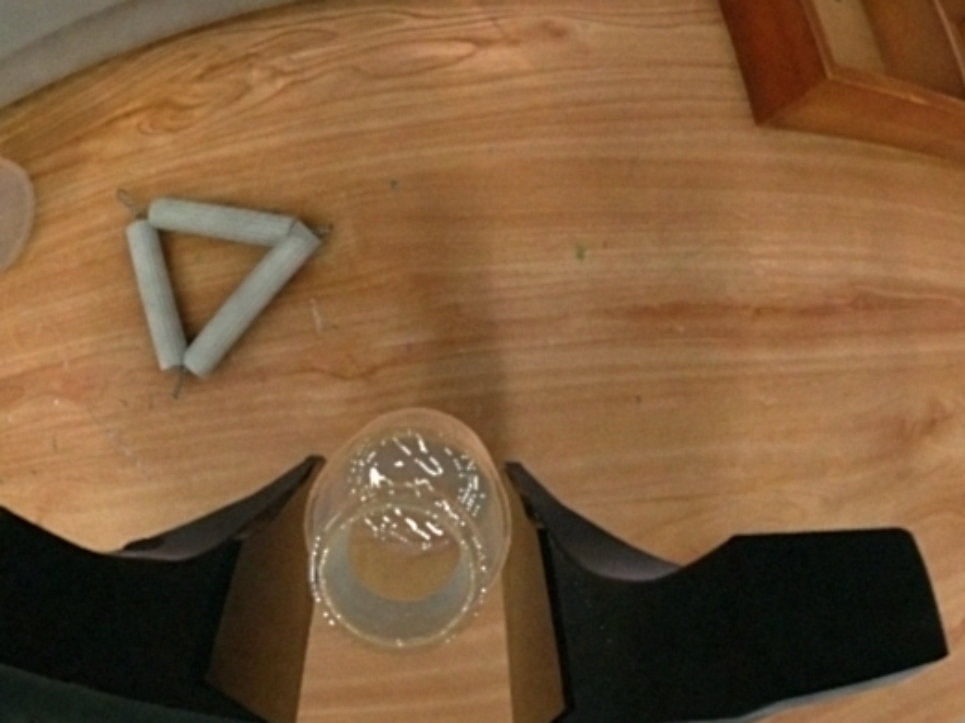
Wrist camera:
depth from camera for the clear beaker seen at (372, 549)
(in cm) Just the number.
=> 15.9
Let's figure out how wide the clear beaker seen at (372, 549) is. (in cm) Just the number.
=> 4.4
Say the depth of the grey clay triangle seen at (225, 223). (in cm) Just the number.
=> 16.8
